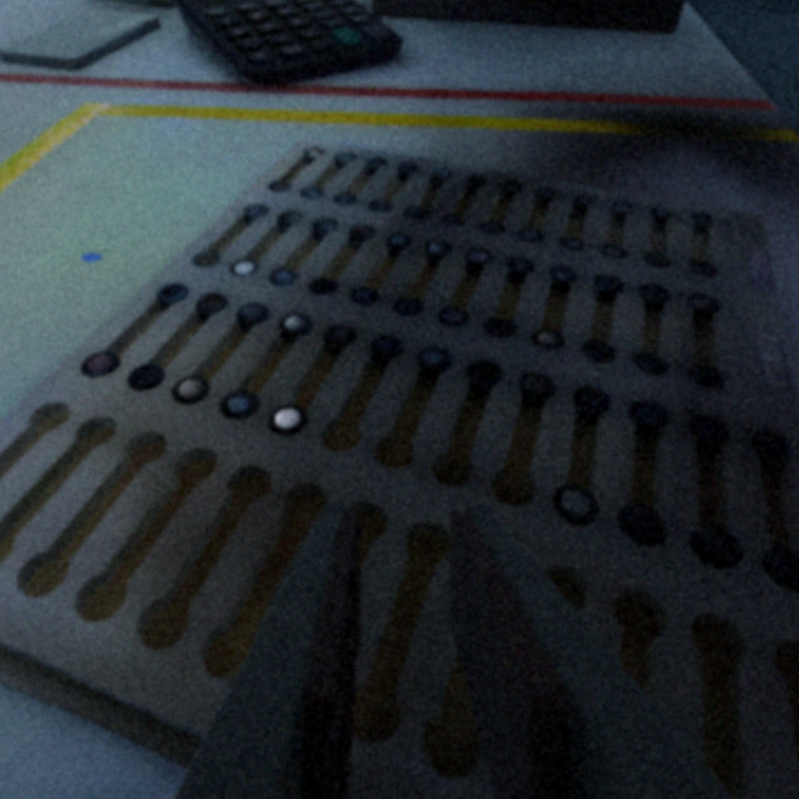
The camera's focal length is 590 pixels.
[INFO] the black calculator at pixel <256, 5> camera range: 0.402 meters
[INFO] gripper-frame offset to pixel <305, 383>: Left 0.027 meters, up 0.026 meters and forward 0.080 meters
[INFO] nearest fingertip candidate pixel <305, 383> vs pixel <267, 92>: Pixel <305, 383>
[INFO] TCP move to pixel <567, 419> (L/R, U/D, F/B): Right 0.048 meters, up 0.017 meters and forward 0.065 meters
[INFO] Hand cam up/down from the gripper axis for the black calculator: Up
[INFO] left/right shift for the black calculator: Left 0.089 meters
